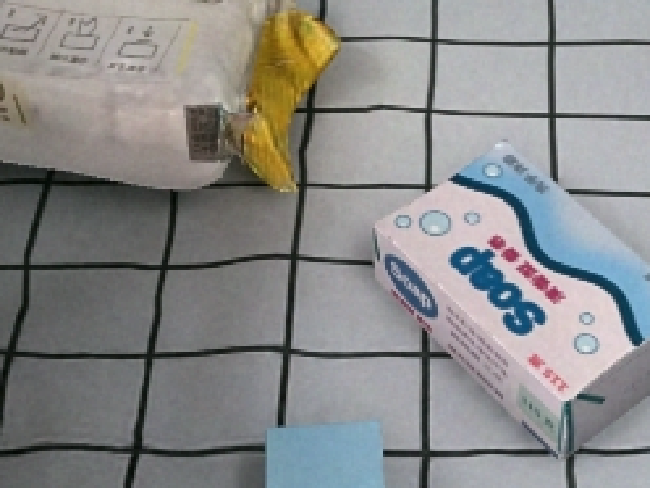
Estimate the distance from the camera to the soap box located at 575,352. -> 19.3 inches.
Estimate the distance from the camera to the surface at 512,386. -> 19.9 inches.
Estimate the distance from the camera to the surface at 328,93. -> 24.2 inches.
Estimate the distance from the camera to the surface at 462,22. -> 25.0 inches.
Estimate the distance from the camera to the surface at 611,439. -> 20.0 inches.
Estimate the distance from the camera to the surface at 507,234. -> 20.5 inches.
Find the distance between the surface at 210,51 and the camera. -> 22.1 inches.
